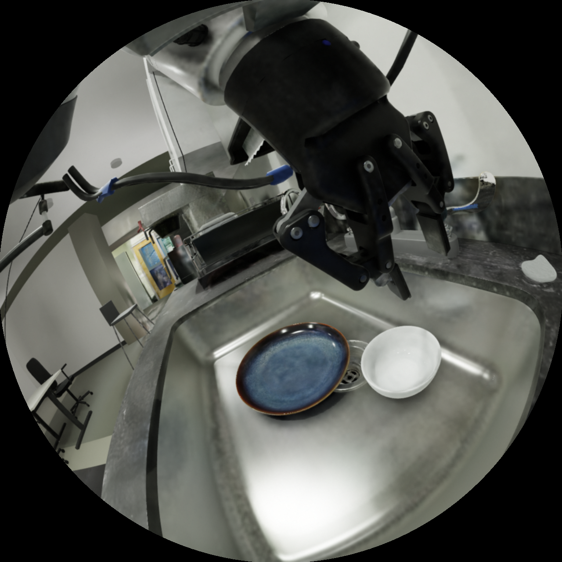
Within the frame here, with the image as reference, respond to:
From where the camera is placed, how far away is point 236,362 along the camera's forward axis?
43.1 cm

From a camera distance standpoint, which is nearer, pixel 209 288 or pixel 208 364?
pixel 208 364

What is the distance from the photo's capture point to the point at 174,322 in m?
0.418

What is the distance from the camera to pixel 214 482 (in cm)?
14.5

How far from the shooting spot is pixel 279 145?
0.075m

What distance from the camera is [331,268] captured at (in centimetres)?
9.7

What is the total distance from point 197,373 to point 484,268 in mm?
545

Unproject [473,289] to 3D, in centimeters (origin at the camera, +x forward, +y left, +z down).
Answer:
(15.1, -23.0, 1.0)

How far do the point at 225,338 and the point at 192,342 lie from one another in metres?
0.088

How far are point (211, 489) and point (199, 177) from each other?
32.2 centimetres

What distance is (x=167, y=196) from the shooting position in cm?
77.1

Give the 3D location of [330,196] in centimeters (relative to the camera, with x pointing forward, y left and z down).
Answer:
(8.5, -2.4, -4.0)

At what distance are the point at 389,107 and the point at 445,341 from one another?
31.1 cm

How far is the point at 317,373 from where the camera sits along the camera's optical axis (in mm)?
312

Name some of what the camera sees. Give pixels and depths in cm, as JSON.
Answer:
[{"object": "faucet handle", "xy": [481, 201], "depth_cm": 14.5}, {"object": "blue plate", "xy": [304, 359], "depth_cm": 35.4}, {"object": "white bowl", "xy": [390, 369], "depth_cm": 25.0}, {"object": "black rectangular container", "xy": [221, 252], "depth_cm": 55.3}]

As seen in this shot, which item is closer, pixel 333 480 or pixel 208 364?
pixel 333 480

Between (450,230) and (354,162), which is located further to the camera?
(450,230)

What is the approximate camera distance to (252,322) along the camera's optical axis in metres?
0.512
